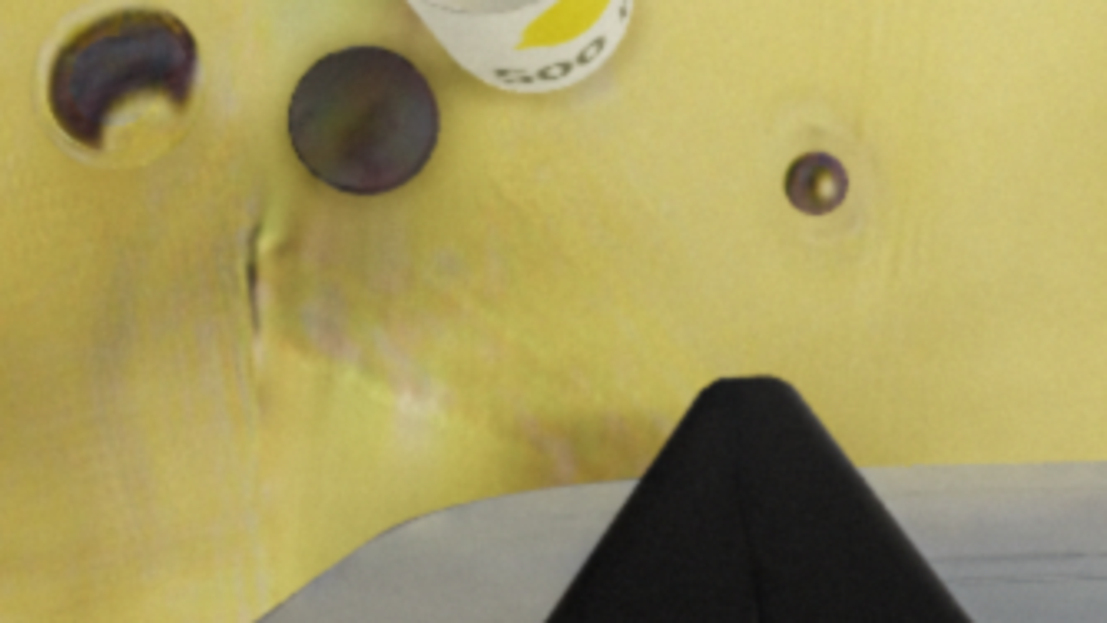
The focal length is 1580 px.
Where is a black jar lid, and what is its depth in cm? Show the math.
Location: (372, 147)
Edges: (289, 120), (440, 120)
Span in pixels = 440 - 289 = 151 px
True span ≈ 4.6 cm
Depth = focal length · true span / span in pixels = 1580 · 4.6 / 151 = 48.1 cm
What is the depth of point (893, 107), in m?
0.48
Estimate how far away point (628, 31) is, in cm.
48.8
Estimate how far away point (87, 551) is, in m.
0.48
